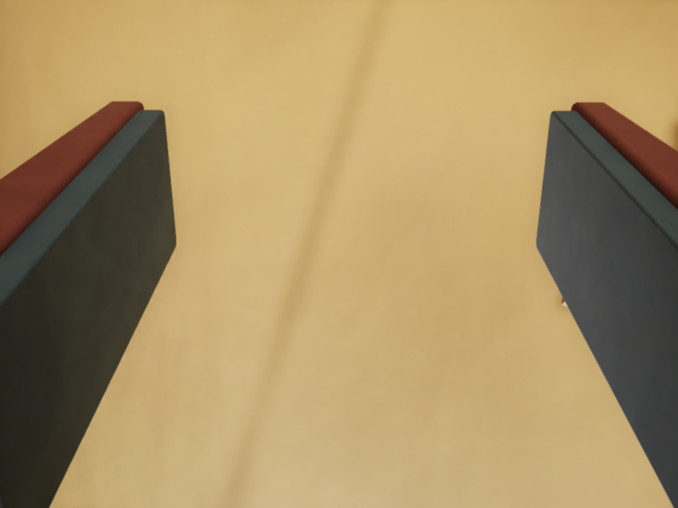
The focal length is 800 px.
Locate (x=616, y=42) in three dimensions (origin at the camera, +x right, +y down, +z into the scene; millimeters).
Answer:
(52, -40, 150)

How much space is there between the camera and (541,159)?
15.3 centimetres

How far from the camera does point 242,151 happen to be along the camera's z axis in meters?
0.158

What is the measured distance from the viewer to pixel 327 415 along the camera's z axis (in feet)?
0.522

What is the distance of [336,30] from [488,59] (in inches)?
1.18

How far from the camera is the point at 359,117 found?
156mm

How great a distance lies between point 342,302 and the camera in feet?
0.518

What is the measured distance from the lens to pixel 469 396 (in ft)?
0.513

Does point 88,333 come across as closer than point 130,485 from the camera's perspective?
Yes

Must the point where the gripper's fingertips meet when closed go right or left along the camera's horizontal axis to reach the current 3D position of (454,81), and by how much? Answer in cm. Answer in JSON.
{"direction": "right", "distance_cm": 2.0}

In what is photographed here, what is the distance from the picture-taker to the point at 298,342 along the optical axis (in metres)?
0.159

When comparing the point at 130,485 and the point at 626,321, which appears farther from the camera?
the point at 130,485

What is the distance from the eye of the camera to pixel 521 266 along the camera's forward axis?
15.4cm

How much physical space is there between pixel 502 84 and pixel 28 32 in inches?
3.76

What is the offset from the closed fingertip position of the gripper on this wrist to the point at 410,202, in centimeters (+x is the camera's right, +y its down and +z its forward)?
(1.2, 0.1, 4.6)

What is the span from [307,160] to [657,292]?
0.098 metres

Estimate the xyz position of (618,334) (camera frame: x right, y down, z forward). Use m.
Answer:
(0.027, 0.008, 0.077)

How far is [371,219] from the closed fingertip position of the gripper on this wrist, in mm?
47

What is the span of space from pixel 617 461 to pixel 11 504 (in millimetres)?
127

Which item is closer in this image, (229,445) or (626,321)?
(626,321)

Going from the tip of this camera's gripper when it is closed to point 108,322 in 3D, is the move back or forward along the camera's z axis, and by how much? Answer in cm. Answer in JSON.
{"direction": "back", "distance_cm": 3.0}

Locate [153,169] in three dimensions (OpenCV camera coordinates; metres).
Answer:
(-0.023, -0.010, 0.097)

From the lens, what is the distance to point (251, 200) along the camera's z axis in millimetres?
158

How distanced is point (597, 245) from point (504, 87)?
7.6 cm
